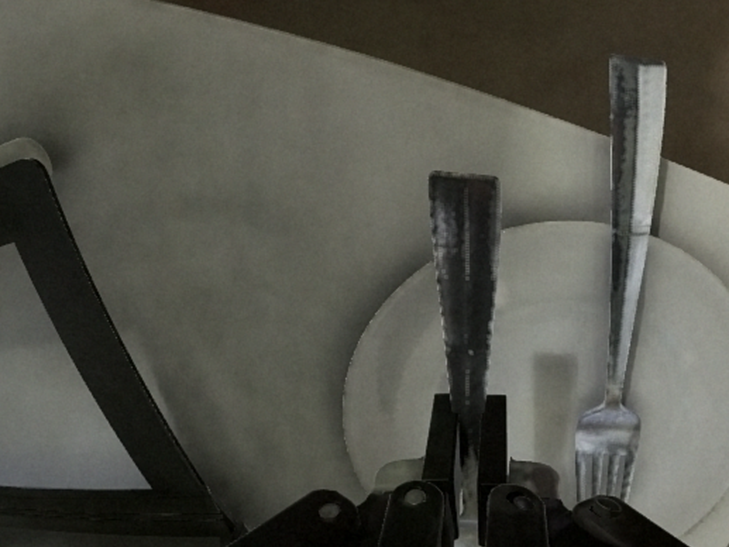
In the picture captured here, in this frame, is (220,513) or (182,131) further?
(220,513)

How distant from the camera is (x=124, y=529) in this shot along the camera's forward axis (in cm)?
27.1

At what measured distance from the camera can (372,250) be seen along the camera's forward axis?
23.1 cm

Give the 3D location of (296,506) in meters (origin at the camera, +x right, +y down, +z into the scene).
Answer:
(-0.016, 0.049, 0.124)

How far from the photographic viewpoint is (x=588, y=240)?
0.20 m

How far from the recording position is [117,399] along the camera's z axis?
22.8 centimetres

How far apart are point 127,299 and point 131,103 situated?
0.277 feet

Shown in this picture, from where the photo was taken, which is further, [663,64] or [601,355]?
[601,355]

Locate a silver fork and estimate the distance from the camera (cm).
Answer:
(640,136), 18.1 cm

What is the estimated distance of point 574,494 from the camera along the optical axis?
24.6 centimetres

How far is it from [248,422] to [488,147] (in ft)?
0.52

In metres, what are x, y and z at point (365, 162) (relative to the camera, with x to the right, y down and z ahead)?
(0.000, -0.040, 0.221)

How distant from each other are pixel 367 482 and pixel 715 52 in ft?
2.93

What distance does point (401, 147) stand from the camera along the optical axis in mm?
216

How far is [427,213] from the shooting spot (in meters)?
0.22

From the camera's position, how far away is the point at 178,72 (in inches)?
8.81

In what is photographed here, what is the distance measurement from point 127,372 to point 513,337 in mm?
148

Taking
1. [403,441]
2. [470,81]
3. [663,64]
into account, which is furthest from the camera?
[470,81]
